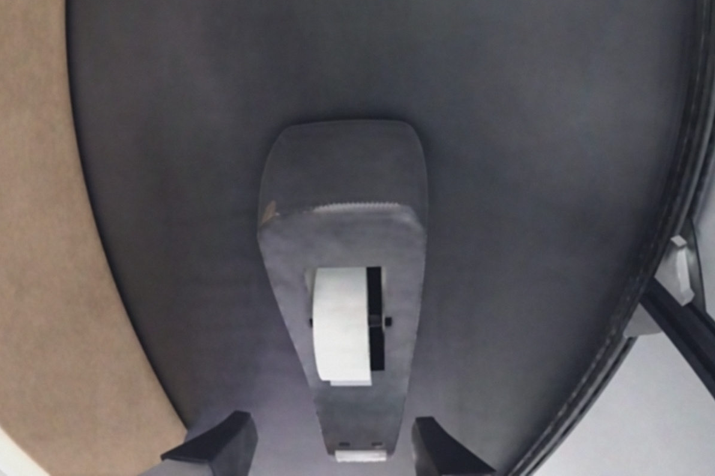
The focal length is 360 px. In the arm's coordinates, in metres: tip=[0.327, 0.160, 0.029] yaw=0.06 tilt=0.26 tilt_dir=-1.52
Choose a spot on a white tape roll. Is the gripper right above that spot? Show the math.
White tape roll: pixel (335, 345)
Spot straight below the gripper: (340, 331)
Gap right in the picture ≈ -0.002 m
Gap up in the picture ≈ -0.005 m
Picture right, in the arm's axes = (cos(yaw), sin(yaw)) = (cos(0.06), sin(0.06)) = (0.998, 0.060)
Picture up, in the arm's axes = (-sin(yaw), cos(yaw)) = (-0.060, 0.998)
Move = gap right × picture right + gap up × picture up = -0.002 × (0.998, 0.060) + (-0.005) × (-0.060, 0.998) = (-0.002, -0.005) m
New position = tip + move = (0.327, 0.160) + (-0.002, -0.005) = (0.325, 0.155) m
Distance to move = √((-0.002)² + (-0.005)²) = 0.005 m
Lined up (within 0.02 m)? 0.005 < 0.02, so yes
